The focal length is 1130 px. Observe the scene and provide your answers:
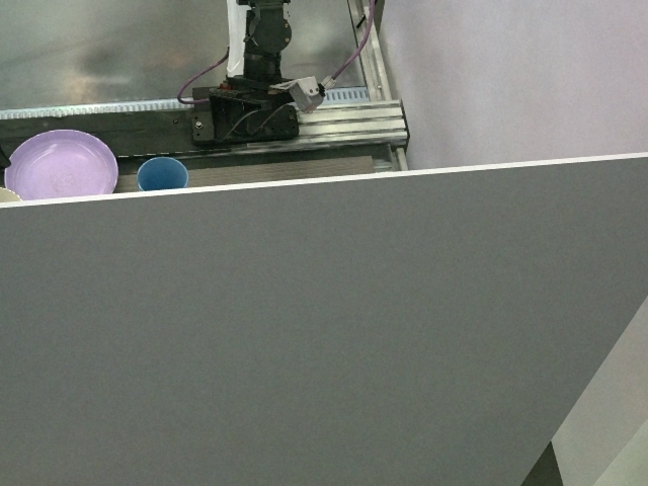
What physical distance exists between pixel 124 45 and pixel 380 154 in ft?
1.82

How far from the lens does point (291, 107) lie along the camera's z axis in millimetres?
2179

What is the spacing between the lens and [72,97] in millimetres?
2171

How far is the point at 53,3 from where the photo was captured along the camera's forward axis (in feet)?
7.52

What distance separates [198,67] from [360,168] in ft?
1.28

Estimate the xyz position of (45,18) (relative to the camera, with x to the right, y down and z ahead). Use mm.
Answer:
(-556, -447, 2269)

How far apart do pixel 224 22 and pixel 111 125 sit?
34.1 centimetres

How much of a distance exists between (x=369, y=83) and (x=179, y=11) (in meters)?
0.42

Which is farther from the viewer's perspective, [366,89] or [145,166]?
[366,89]

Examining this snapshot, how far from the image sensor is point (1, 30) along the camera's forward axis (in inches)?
88.30

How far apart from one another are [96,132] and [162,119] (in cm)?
12.5

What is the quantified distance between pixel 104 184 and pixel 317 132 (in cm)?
41.6

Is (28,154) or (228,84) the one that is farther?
(28,154)

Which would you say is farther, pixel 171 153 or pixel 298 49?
pixel 298 49

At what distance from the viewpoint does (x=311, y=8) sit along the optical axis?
2.35m

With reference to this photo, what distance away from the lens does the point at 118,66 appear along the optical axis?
7.289ft

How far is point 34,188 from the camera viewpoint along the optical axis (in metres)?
2.05

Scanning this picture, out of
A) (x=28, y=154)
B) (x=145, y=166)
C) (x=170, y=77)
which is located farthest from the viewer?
(x=170, y=77)

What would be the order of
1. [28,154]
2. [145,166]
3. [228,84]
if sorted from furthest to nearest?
[28,154] → [145,166] → [228,84]

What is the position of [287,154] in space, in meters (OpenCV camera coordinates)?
(-0.070, -0.169, 2.160)

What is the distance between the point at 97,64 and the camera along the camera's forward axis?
87.39 inches

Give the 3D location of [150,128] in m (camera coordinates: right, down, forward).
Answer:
(-0.328, -0.217, 2.146)

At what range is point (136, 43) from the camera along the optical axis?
225.7 cm
